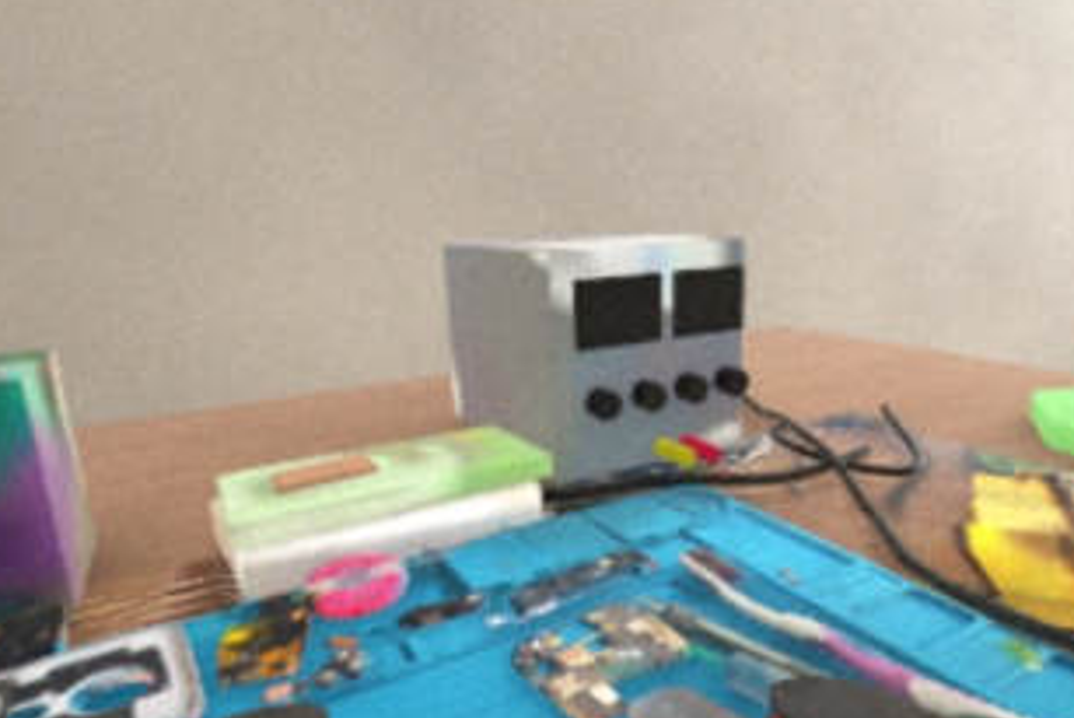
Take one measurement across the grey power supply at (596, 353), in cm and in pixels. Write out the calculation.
Physical span: about 16.6 cm
Edges: (594, 234), (600, 475)
Span in the image = sqrt((600 - 594)^2 + (475 - 234)^2) = 241 px
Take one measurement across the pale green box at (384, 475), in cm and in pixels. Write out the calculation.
Physical span: about 17.0 cm
Edges: (224, 516), (521, 441)
Span in the image = sqrt((521 - 224)^2 + (516 - 441)^2) = 306 px
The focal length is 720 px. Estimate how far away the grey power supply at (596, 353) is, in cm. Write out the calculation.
Distance = focal length * physical span / span in the image = 720 * 16.6 / 241 = 49.6 cm
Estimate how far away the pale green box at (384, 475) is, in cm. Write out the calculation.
Distance = focal length * physical span / span in the image = 720 * 17.0 / 306 = 40.0 cm
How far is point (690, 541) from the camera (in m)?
0.380
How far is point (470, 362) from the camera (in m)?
0.585
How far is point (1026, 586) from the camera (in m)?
0.320
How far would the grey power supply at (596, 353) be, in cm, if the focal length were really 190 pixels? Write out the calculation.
Distance = focal length * physical span / span in the image = 190 * 16.6 / 241 = 13.1 cm
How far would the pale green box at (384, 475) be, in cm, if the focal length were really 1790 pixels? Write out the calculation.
Distance = focal length * physical span / span in the image = 1790 * 17.0 / 306 = 99.4 cm
